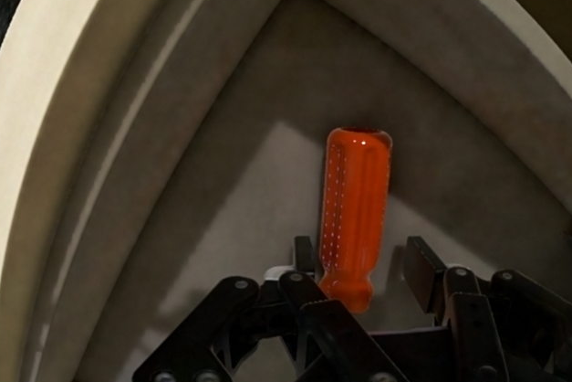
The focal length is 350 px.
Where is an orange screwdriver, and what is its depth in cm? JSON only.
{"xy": [365, 205], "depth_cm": 14.6}
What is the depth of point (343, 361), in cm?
7.2
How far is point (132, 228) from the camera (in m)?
0.153
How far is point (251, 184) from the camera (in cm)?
17.4
